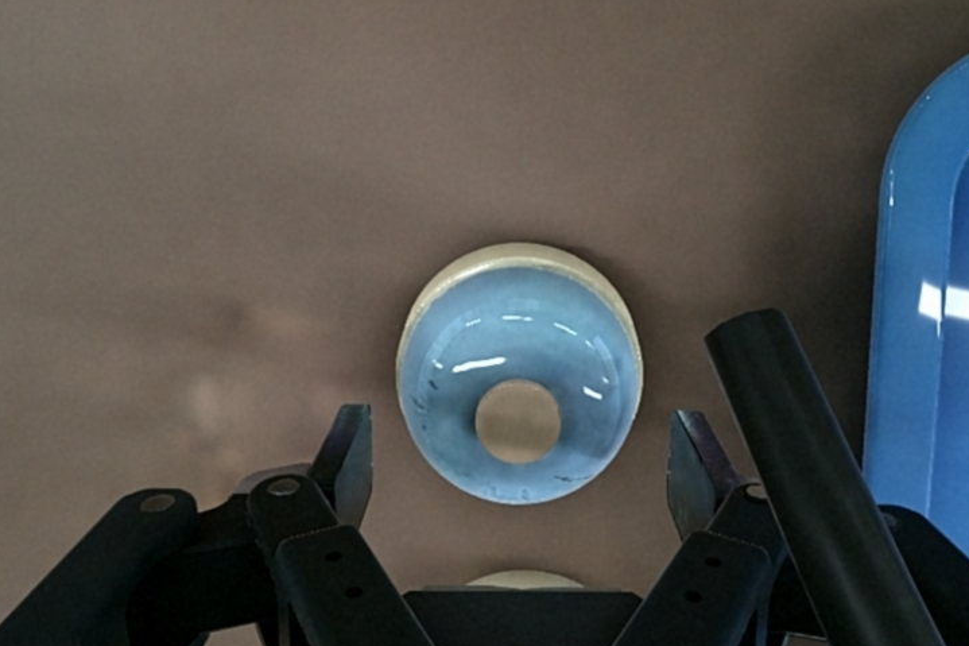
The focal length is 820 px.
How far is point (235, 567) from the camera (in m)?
0.136
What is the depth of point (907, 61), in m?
0.216
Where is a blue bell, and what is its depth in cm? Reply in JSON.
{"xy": [520, 414], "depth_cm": 18.7}
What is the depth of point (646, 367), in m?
0.233
